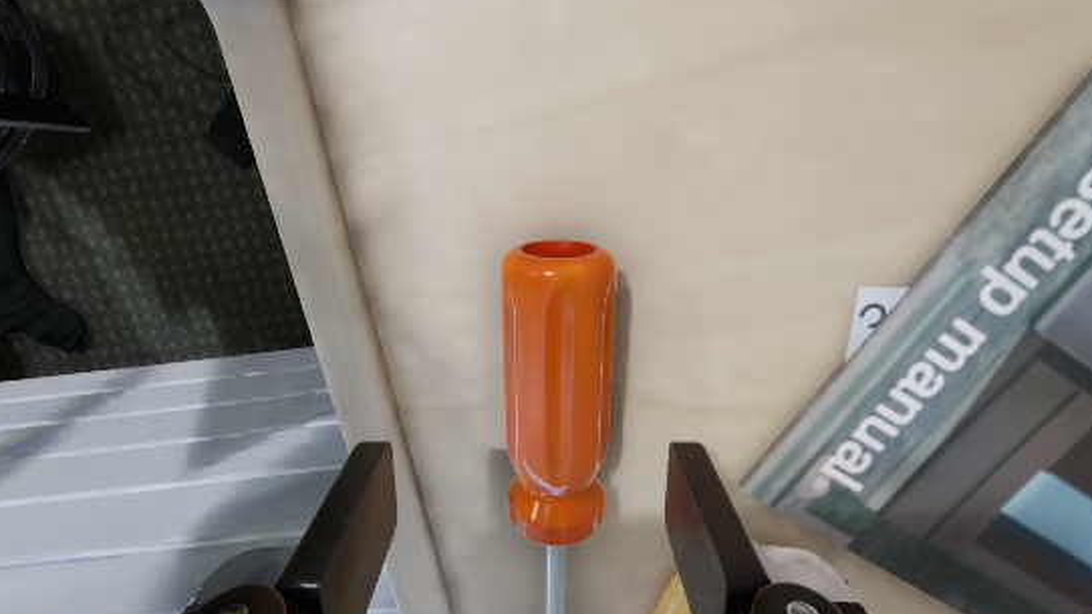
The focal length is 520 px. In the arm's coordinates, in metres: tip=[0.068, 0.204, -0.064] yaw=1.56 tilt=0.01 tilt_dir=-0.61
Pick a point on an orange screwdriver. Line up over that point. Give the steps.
Orange screwdriver: at (561, 464)
Going straight down, the gripper lands at: (531, 417)
Error right in the image: about 0.008 m
Error up in the image: about -0.014 m
Image right, in the arm's axes = (cos(yaw), sin(yaw)) = (cos(1.56), sin(1.56)) = (0.011, 1.000)
Image up, in the arm's axes = (-sin(yaw), cos(yaw)) = (-1.000, 0.011)
Move = error right * image right + error up * image up = 0.008 * (0.011, 1.000) + (-0.014) * (-1.000, 0.011) = (0.014, 0.008) m
Goal = tip + move = (0.068, 0.204) + (0.014, 0.008) = (0.082, 0.212) m
Distance to move = sqrt(0.014^2 + 0.008^2) = 0.016 m
Already lined up (within 0.02 m)? 0.016 < 0.02, so yes
